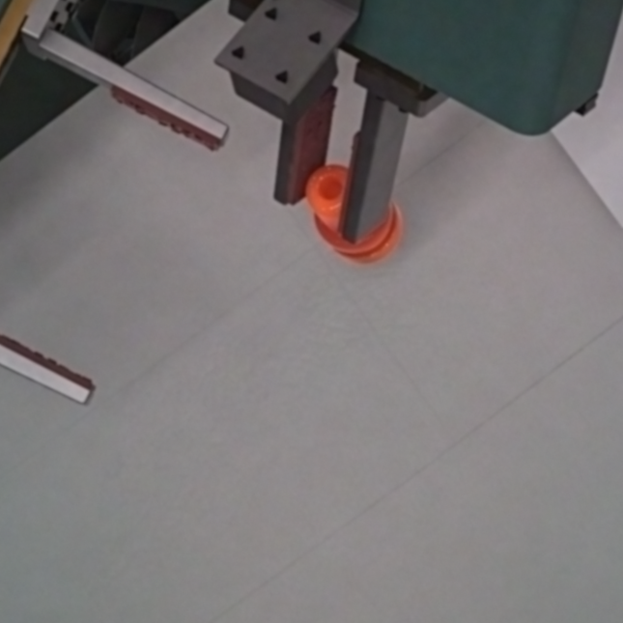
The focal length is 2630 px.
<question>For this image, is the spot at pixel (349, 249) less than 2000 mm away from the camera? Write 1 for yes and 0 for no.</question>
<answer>1</answer>
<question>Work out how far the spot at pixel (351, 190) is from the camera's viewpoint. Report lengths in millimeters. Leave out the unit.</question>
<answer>821</answer>
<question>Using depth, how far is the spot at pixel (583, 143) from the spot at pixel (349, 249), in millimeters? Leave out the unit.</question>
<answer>113</answer>
